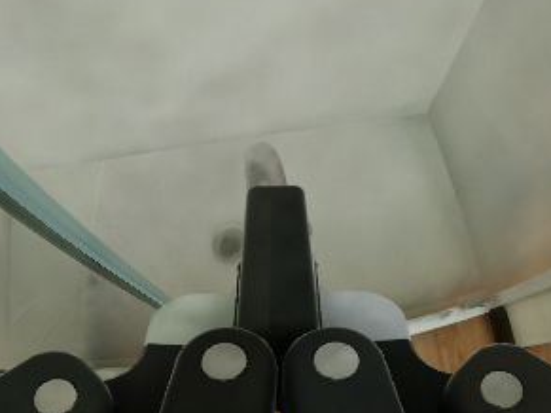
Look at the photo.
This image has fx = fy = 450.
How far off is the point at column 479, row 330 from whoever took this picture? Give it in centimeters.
Approx. 128.7 cm
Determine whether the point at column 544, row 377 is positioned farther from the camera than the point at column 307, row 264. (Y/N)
N
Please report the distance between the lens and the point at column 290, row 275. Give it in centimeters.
Approx. 6.3 cm
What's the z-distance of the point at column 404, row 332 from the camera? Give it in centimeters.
Approx. 5.7 cm
